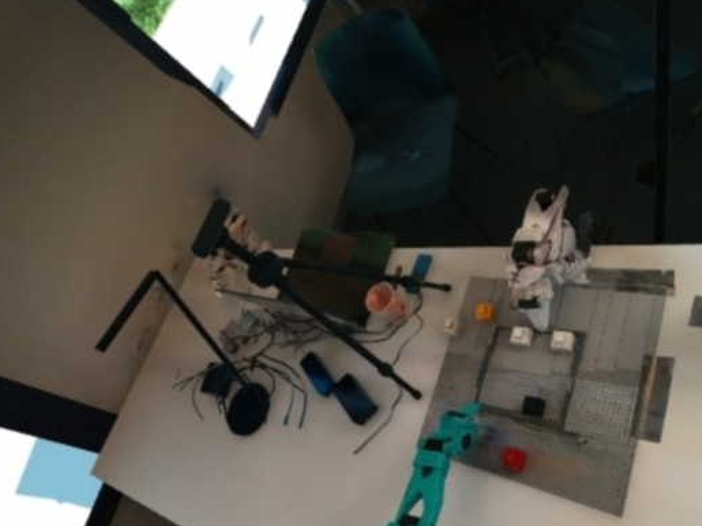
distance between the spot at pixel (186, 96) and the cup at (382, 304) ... 1.26 meters
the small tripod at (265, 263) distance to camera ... 0.92 meters
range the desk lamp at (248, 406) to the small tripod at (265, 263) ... 0.65 meters
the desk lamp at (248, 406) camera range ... 1.43 meters
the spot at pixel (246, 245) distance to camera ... 1.69 meters
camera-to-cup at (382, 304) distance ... 1.32 meters
